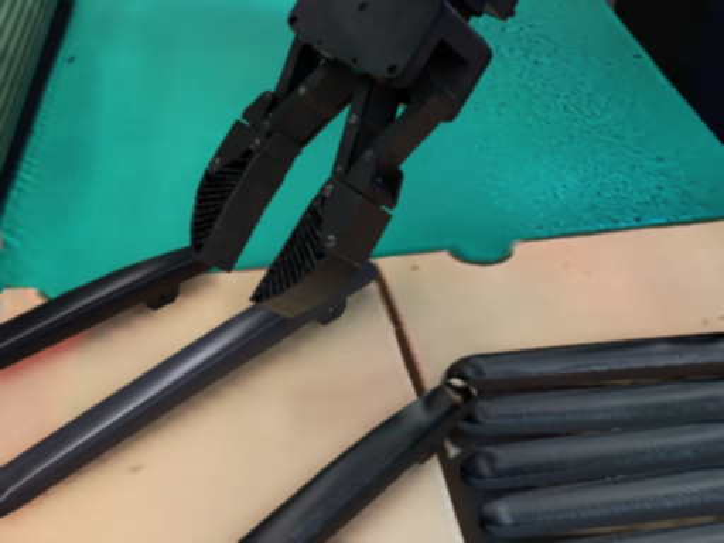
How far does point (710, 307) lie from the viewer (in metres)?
0.574

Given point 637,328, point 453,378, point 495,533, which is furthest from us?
point 637,328

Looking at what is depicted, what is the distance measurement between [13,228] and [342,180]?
0.274 meters

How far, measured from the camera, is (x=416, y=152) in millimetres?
722

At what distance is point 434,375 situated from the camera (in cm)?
52.8

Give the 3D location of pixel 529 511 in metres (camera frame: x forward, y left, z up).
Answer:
(0.443, -0.072, -0.104)

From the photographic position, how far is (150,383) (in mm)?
495

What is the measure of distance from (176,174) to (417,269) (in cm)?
19.6

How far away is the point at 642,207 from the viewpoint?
66.4 centimetres

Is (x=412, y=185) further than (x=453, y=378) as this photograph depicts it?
Yes

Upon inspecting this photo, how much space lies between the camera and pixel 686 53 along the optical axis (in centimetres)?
108.8

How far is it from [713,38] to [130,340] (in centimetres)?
77.8

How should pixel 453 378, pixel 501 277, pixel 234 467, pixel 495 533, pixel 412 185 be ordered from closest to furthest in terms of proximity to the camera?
pixel 495 533 < pixel 234 467 < pixel 453 378 < pixel 501 277 < pixel 412 185

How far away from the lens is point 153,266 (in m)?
0.565

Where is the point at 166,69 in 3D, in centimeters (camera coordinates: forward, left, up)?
(83.0, 15.9, 16.3)

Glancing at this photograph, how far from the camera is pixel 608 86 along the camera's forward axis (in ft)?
2.641

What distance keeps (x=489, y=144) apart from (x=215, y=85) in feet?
0.746

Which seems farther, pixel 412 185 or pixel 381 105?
pixel 412 185

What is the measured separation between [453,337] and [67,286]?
22.6 cm

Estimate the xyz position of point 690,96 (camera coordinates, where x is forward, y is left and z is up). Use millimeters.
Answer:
(1114, -357, 190)

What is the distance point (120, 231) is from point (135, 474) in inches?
8.36

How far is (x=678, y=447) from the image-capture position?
1.531ft

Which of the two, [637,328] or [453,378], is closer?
[453,378]
